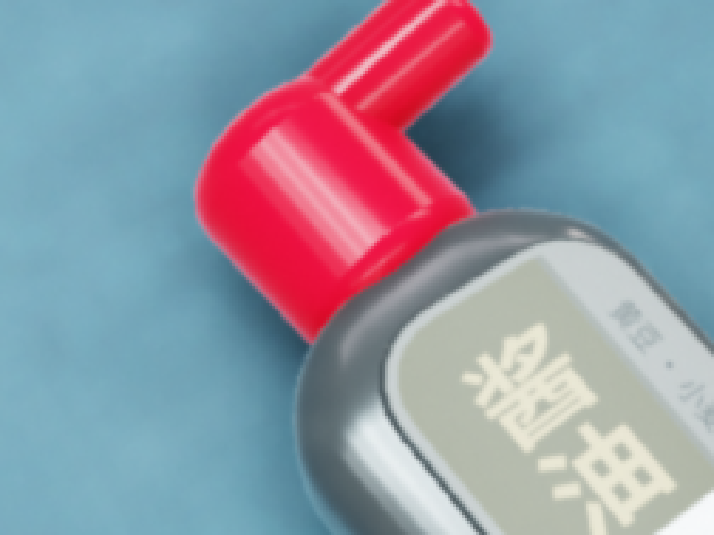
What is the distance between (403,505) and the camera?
0.345 meters

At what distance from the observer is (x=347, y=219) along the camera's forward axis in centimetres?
35.9

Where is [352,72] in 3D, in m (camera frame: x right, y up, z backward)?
(-0.001, 0.024, -0.369)

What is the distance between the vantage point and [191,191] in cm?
39.2

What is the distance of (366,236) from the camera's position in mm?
358

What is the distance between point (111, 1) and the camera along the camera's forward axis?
40.4 centimetres

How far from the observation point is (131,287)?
388 mm

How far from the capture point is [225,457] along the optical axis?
1.241 feet

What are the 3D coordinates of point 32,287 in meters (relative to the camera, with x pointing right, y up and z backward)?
(-0.042, -0.003, -0.388)

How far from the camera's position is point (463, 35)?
1.213ft

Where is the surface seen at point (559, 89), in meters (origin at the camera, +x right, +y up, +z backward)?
(0.027, 0.024, -0.396)

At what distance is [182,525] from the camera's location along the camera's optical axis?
0.375 m
